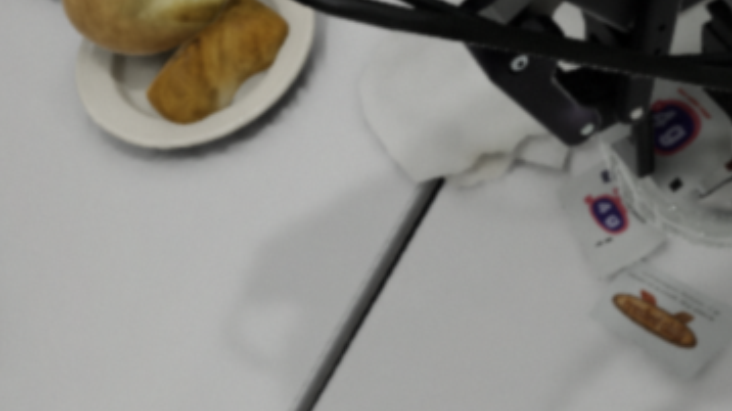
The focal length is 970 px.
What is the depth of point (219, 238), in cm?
52.1
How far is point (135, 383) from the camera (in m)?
0.49
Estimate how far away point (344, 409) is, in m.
0.46
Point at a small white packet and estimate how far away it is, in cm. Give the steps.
Location: (679, 315)
Edges: (615, 279), (719, 349)
Size in the image = sqrt((719 - 615)^2 + (349 - 279)^2) = 125 px
Physical size: about 5.8 cm
Depth = focal length * physical size / size in the image = 970 * 5.8 / 125 = 45.0 cm
